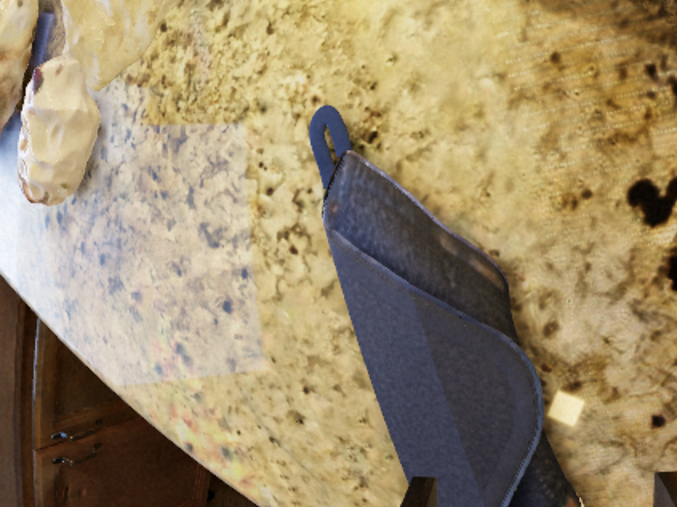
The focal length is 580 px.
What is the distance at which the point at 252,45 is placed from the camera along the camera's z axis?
0.337m

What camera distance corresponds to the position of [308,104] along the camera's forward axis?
1.041 feet

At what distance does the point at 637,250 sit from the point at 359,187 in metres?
0.141

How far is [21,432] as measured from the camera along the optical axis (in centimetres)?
92.9

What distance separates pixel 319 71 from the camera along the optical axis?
12.31 inches

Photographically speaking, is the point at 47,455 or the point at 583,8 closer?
the point at 583,8

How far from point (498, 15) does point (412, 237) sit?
0.388ft

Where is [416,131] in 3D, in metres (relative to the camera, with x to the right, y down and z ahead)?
(0.039, -0.061, 0.285)

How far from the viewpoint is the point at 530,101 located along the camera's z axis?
25.4 centimetres

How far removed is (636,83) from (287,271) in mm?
211

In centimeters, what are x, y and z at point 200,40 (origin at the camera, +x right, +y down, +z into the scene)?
(-9.6, -13.4, 36.0)

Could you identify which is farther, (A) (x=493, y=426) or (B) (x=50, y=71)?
(B) (x=50, y=71)

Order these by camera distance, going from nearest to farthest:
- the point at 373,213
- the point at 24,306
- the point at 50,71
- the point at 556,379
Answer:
the point at 556,379
the point at 373,213
the point at 50,71
the point at 24,306

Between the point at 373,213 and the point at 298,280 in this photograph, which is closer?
the point at 373,213

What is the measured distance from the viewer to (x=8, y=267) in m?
0.508

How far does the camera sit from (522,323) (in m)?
0.264

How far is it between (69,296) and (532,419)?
37.1 centimetres

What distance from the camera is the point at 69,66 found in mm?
379

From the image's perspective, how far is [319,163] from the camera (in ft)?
1.011

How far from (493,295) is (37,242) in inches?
15.84

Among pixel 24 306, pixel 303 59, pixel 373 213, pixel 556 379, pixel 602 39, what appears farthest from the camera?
pixel 24 306

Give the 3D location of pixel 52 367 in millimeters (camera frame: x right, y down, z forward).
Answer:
(-509, 203, 932)

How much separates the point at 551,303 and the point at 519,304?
0.016m
